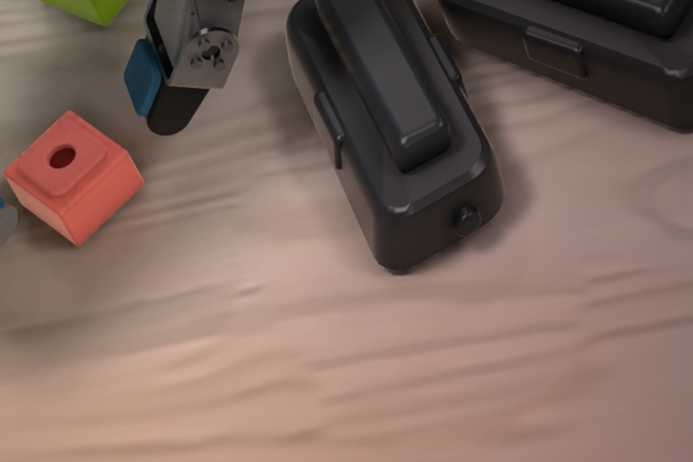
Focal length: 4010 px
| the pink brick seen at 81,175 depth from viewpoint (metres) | 1.33 |
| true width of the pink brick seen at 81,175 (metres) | 0.04 |
